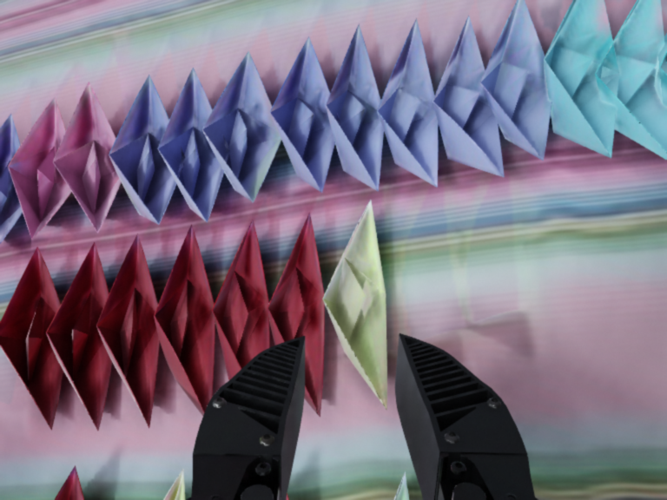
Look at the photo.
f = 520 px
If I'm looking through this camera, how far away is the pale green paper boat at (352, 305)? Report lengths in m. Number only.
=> 0.237
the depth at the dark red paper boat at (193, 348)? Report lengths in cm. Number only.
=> 25.9
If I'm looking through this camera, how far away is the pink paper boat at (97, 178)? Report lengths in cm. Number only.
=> 28.6
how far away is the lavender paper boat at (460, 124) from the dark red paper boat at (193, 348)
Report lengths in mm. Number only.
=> 169
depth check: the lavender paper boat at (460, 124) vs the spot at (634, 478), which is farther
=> lavender paper boat at (460, 124)
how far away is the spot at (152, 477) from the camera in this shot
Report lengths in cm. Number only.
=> 25.1
